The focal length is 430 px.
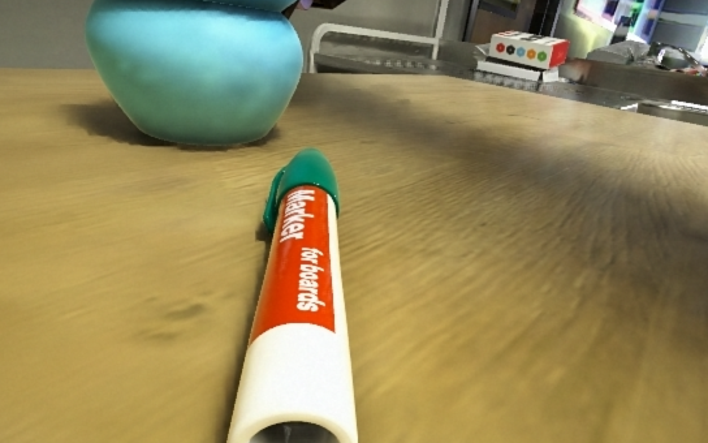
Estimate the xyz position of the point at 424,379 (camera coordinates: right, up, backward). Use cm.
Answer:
(1.4, -3.2, -8.6)

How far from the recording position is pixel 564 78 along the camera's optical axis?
114.2 cm

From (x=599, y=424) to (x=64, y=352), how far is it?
0.336 feet

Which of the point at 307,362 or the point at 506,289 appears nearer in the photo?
the point at 307,362

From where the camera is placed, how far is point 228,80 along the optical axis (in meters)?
0.19

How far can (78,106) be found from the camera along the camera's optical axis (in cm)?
26.0

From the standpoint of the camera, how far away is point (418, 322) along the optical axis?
103mm

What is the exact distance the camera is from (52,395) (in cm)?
7.5

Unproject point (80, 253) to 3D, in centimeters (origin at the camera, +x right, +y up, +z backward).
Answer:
(-7.1, -0.8, -11.6)

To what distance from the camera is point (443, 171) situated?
8.78 inches

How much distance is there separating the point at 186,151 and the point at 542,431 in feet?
0.60

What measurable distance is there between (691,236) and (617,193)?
0.05 meters

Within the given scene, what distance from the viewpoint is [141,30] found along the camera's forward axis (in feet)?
0.58

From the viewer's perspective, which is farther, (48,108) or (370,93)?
(370,93)

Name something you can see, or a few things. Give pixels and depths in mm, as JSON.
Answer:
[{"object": "blue container", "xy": [163, 31], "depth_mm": 177}, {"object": "white flat box", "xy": [497, 63], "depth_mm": 1112}]

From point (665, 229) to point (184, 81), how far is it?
21.4 centimetres

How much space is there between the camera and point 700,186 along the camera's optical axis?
25.6 centimetres

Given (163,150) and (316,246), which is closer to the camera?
(316,246)
